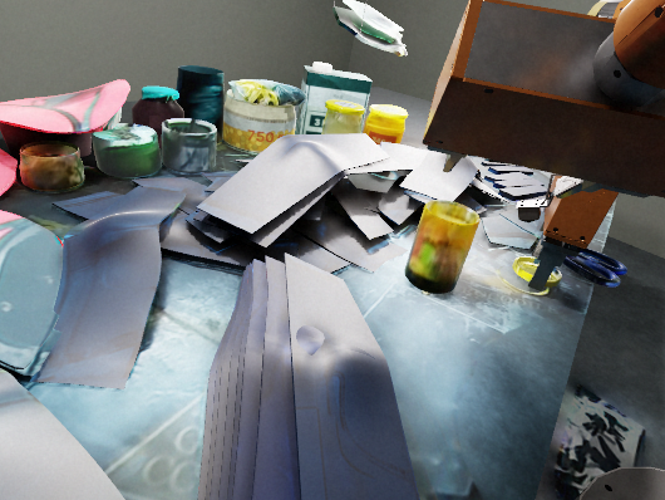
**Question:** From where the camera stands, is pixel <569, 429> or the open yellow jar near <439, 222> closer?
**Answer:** The open yellow jar near <439, 222>

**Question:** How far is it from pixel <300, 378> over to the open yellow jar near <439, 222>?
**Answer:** Roughly 24.0 cm

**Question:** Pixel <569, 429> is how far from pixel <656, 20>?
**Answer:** Roughly 145.0 cm

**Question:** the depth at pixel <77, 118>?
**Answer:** Roughly 49.2 cm

